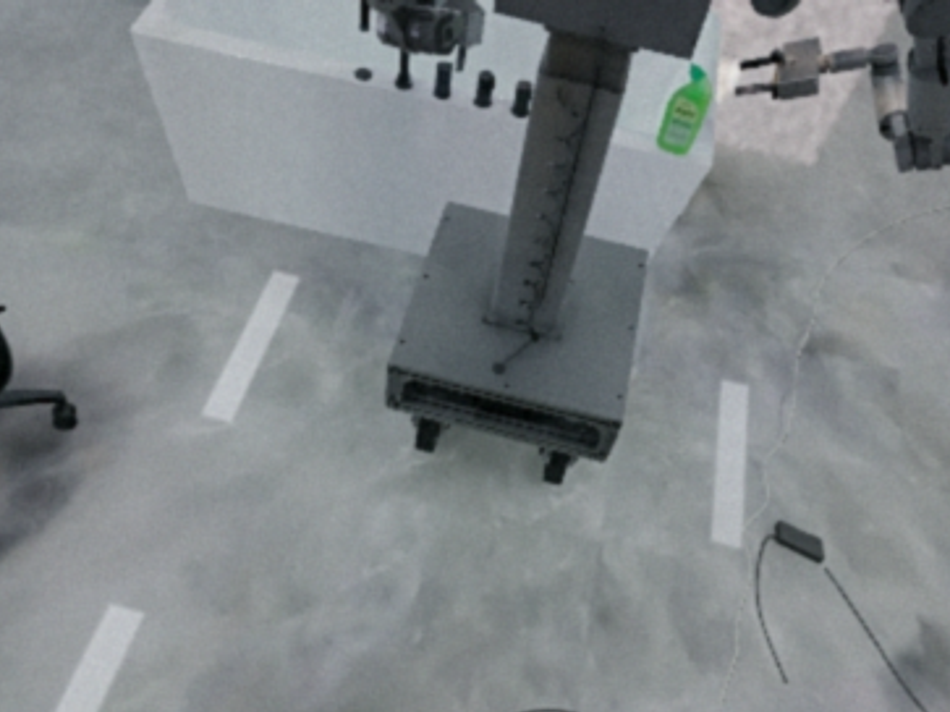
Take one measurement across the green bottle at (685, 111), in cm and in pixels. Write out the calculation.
Actual span ≈ 18.5 cm
Opposite edges: (672, 151), (695, 81)
Span in the image = √((695 - 672)² + (151 - 81)²) = 74 px
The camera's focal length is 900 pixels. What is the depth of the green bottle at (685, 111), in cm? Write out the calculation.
Distance = focal length × actual span / span in the image = 900 × 18.5 / 74 = 225.0 cm
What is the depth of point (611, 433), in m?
1.956
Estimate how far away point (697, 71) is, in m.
2.054
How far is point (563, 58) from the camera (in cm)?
148.2
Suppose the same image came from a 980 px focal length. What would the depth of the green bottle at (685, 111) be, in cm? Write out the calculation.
Distance = focal length × actual span / span in the image = 980 × 18.5 / 74 = 245.0 cm
